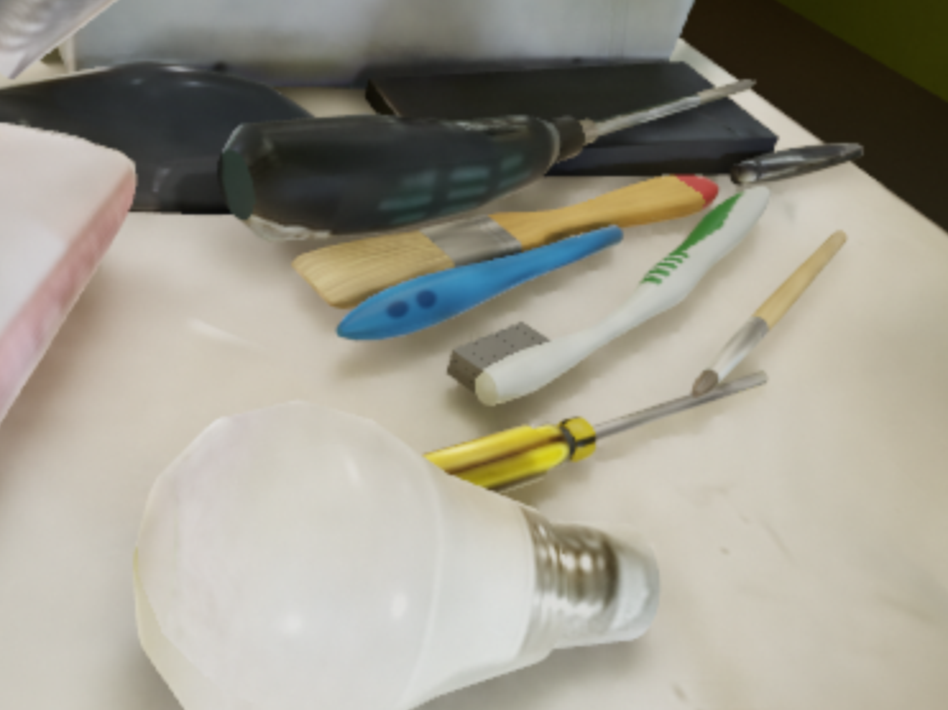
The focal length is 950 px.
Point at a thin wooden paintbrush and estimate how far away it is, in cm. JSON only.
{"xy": [806, 271], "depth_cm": 31.1}
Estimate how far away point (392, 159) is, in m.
0.265
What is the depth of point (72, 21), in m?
0.259
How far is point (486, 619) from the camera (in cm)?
15.9
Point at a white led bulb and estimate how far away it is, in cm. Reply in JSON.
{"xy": [376, 593], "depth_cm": 13.8}
